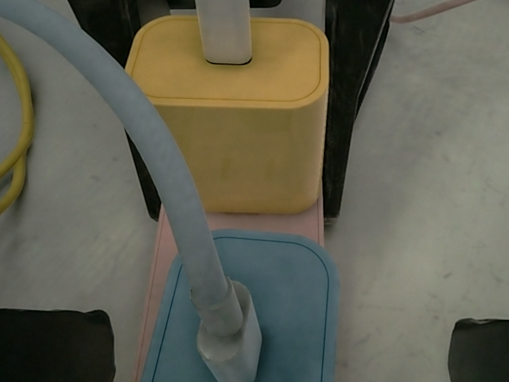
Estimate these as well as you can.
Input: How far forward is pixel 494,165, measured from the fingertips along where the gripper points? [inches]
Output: 3.8 inches.
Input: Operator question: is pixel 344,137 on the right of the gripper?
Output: Yes.
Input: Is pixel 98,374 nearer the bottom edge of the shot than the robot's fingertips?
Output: Yes.
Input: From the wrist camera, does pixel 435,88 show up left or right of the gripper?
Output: Right.
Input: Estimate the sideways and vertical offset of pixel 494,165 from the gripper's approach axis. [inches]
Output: Right by 2.8 inches, down by 0.6 inches.
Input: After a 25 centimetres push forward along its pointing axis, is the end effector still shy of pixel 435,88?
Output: No.
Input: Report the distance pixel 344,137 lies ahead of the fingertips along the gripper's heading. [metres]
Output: 0.060 metres.
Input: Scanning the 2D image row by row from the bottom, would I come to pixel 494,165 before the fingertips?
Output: No.
